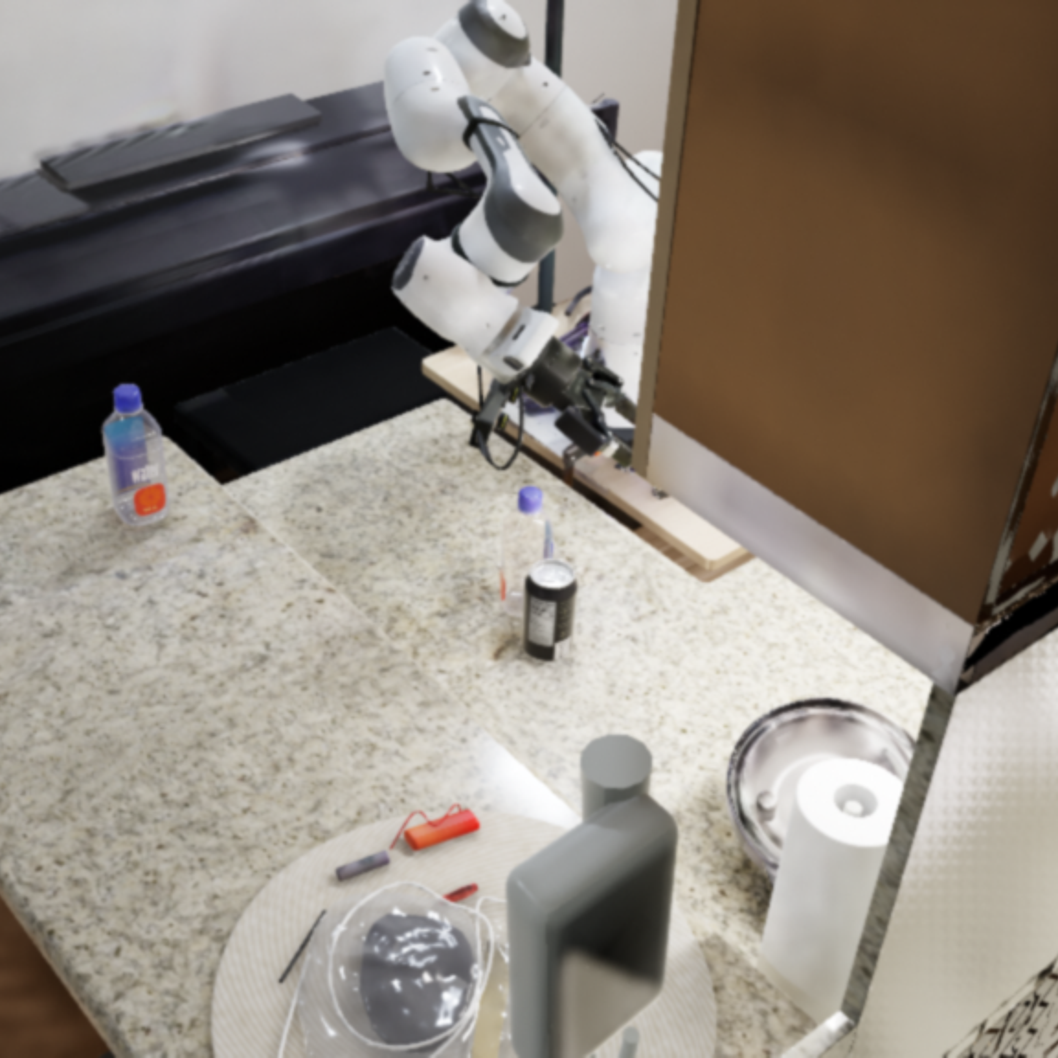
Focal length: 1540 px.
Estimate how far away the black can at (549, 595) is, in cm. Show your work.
True size ≈ 13.1 cm
Endpoints: (546, 662), (552, 558)
Size in pixels = √((552 - 546)² + (662 - 558)²) = 104 px
Distance = focal length · true size / size in pixels = 1540 · 13.1 / 104 = 194.0 cm
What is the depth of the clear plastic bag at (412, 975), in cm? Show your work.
True size ≈ 16.2 cm
Endpoints: (301, 975), (483, 975)
Size in pixels = 483 - 301 = 182 px
Distance = focal length · true size / size in pixels = 1540 · 16.2 / 182 = 137.1 cm
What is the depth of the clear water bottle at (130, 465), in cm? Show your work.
True size ≈ 7.0 cm
Endpoints: (106, 468), (165, 461)
Size in pixels = √((165 - 106)² + (468 - 461)²) = 59 px
Distance = focal length · true size / size in pixels = 1540 · 7.0 / 59 = 182.7 cm
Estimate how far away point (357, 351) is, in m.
3.285
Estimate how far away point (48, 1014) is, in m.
1.729
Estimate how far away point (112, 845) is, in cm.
149.9
